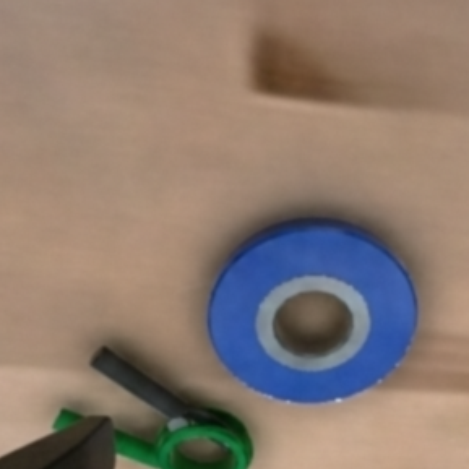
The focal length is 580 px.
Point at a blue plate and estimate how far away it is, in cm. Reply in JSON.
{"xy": [361, 258], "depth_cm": 16.6}
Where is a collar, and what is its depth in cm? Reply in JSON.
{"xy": [216, 432], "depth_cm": 19.6}
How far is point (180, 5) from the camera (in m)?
0.139
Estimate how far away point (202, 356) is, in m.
0.194
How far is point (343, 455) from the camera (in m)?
0.220
